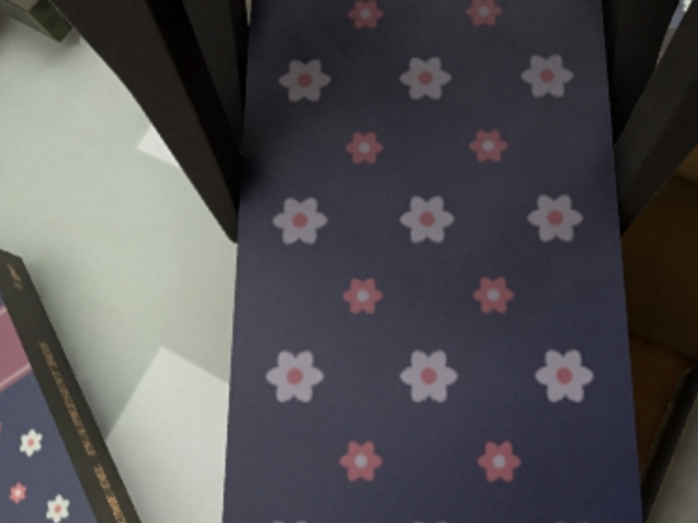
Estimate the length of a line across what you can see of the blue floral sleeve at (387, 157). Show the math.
True size ≈ 6.0 cm
Edge pixels: (242, 157), (614, 157)
Apparent size = 614 − 242 = 372 px
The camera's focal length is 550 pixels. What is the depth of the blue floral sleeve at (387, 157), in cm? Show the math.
Depth = focal length × true size / apparent size = 550 × 6.0 / 372 = 8.9 cm
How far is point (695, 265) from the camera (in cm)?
58.5
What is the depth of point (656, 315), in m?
0.765
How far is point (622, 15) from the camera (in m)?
0.090
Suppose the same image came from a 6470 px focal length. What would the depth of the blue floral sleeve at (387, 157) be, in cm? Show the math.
Depth = focal length × true size / apparent size = 6470 × 6.0 / 372 = 104.4 cm
